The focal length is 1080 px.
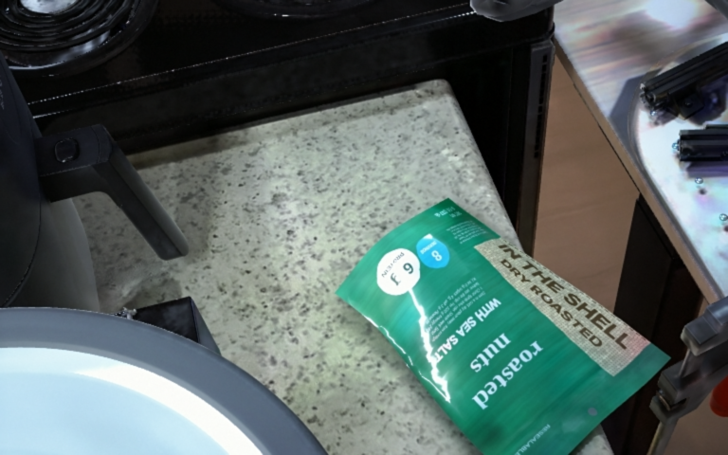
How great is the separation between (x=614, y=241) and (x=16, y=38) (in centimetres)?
123.4

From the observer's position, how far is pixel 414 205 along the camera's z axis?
841 millimetres

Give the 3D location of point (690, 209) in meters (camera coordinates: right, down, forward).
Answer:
(0.261, -0.014, 0.866)

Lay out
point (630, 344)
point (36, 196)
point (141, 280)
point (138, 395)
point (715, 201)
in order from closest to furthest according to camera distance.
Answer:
1. point (138, 395)
2. point (36, 196)
3. point (630, 344)
4. point (141, 280)
5. point (715, 201)

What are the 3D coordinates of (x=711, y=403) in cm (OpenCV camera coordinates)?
(30.6, 15.5, 95.1)

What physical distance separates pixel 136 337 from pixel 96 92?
1.535ft

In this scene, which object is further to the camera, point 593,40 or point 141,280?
point 593,40

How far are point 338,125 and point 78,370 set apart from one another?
503 millimetres

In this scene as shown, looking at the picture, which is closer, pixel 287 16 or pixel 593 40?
pixel 287 16

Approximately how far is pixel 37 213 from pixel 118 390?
0.26 meters

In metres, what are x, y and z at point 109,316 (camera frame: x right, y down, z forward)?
(-0.102, 0.036, 0.434)

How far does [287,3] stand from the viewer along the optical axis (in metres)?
0.96

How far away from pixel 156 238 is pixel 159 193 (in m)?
0.12

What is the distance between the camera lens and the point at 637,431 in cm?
132.2

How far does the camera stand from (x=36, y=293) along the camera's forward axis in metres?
0.64

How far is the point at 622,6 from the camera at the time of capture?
1.03 metres

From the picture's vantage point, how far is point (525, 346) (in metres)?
0.74

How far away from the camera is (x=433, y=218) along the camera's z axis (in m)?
0.78

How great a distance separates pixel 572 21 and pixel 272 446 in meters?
0.72

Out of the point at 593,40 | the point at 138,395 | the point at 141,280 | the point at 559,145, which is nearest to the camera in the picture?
the point at 138,395

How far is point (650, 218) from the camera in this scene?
3.472ft

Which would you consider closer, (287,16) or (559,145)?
(287,16)

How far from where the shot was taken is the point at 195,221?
84.4cm
